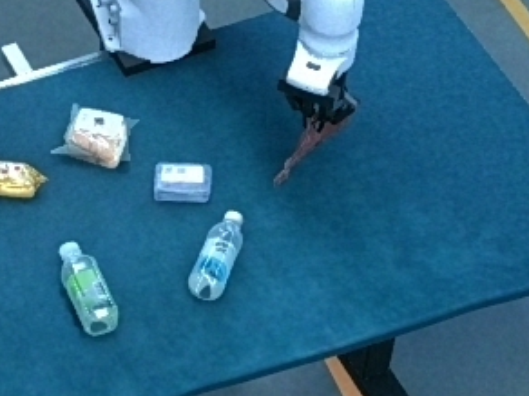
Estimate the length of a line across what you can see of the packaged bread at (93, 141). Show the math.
Actual span ≈ 8.7 cm
Edges: (88, 162), (102, 110)
Span in the image = √((102 − 88)² + (162 − 110)²) = 54 px
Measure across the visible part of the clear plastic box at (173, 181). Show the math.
Actual span ≈ 8.9 cm
Edges: (154, 180), (209, 183)
Span in the image = √((209 − 154)² + (183 − 180)²) = 55 px
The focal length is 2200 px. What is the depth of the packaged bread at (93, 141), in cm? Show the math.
Depth = focal length × actual span / span in the image = 2200 × 8.7 / 54 = 354.4 cm
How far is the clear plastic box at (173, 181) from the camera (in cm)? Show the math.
Depth = focal length × actual span / span in the image = 2200 × 8.9 / 55 = 356.0 cm
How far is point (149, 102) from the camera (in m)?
3.678
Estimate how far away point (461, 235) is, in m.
3.501
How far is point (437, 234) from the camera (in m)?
3.503
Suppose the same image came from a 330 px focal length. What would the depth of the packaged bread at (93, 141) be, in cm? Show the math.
Depth = focal length × actual span / span in the image = 330 × 8.7 / 54 = 53.2 cm
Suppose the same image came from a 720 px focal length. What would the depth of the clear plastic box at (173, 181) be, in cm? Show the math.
Depth = focal length × actual span / span in the image = 720 × 8.9 / 55 = 116.5 cm
